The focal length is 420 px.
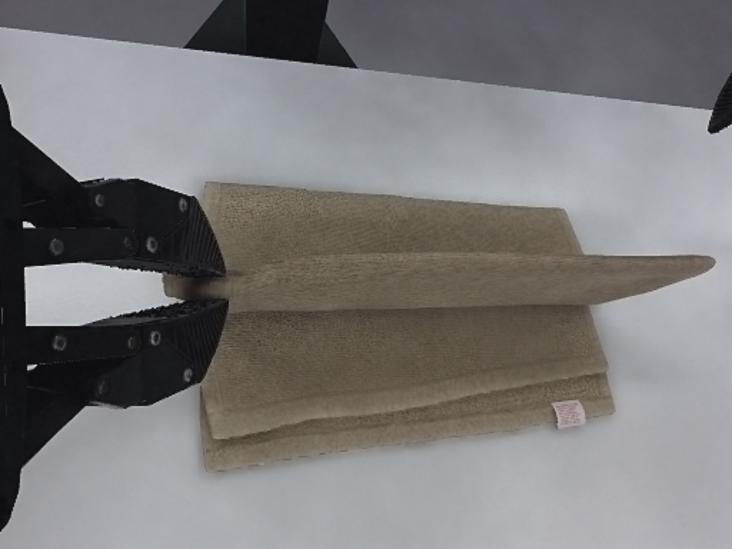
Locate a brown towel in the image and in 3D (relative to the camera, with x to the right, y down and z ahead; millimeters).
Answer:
(465, 348), at (79, 58, 334)

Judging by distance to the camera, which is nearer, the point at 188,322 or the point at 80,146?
the point at 188,322

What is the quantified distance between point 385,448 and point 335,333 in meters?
0.088

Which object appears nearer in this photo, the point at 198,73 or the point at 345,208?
the point at 345,208

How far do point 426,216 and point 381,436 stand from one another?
180 mm

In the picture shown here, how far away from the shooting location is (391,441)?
0.296m

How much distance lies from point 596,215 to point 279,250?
1.085 feet

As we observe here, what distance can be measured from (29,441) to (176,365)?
0.173 ft

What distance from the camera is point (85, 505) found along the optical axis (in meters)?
0.244

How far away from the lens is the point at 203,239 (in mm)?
171

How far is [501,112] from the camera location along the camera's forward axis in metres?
0.455

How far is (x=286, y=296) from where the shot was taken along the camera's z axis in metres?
0.257

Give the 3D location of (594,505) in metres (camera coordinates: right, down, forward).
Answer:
(0.175, 0.177, 0.323)

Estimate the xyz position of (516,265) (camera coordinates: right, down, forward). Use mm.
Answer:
(87, -5, 242)

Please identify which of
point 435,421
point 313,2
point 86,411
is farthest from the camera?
point 313,2

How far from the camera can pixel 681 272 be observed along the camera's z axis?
27.2 centimetres

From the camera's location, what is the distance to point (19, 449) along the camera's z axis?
72 mm

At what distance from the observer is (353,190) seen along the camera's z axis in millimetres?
370
